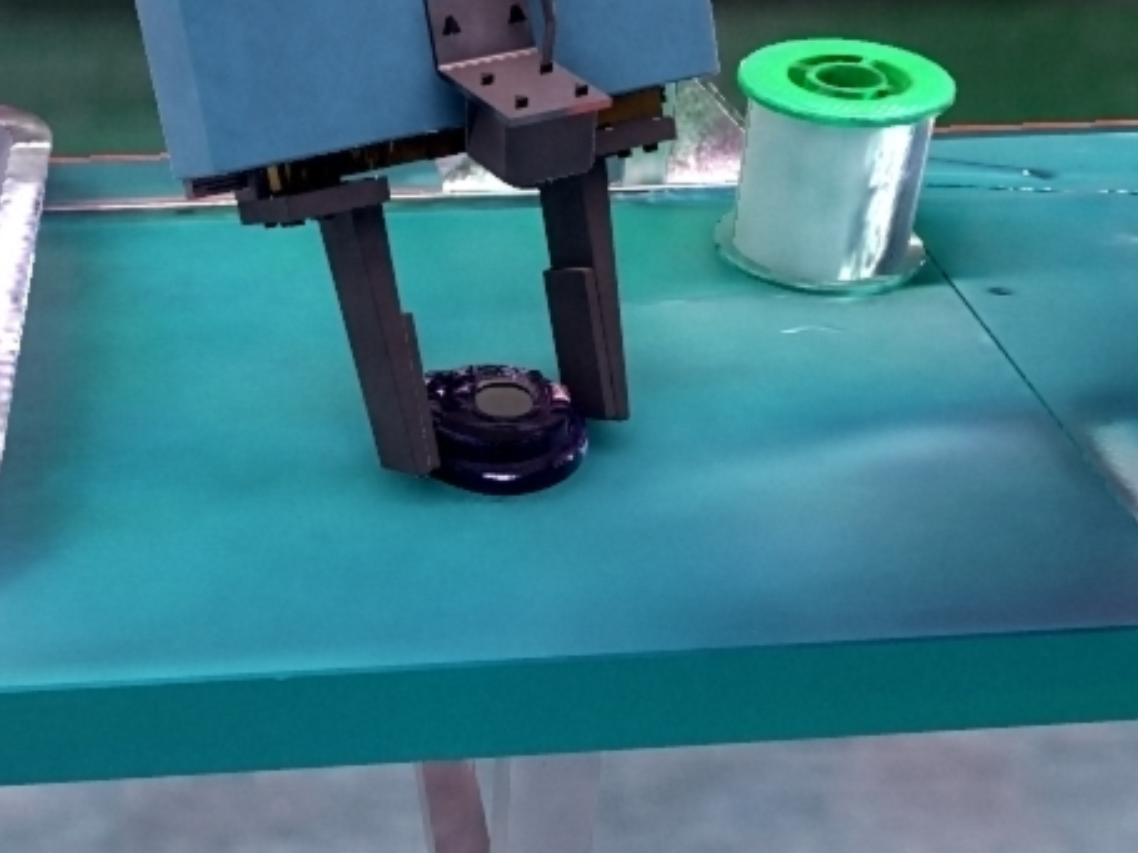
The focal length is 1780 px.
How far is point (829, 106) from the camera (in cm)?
52.8
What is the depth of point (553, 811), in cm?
79.0
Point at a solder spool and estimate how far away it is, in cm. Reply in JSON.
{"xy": [834, 171], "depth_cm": 53.6}
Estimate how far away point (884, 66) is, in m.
0.556
